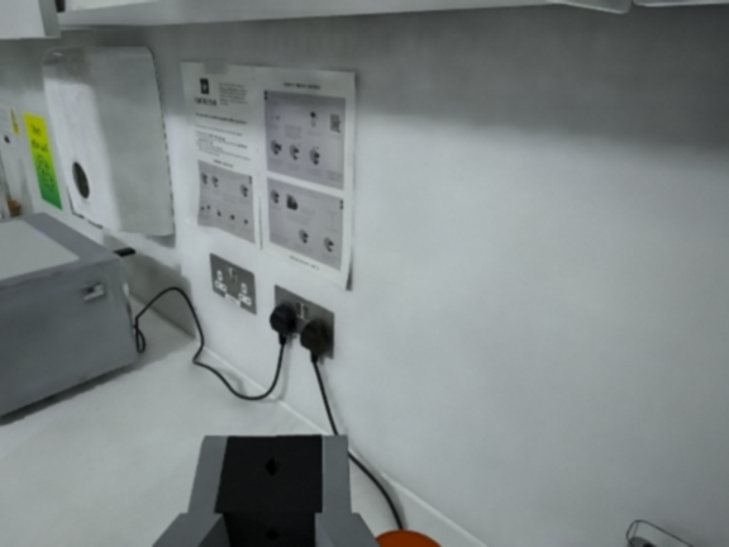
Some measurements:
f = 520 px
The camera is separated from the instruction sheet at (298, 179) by 771 mm.
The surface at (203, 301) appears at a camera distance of 1090 mm.
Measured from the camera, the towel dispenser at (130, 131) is 952 mm away.
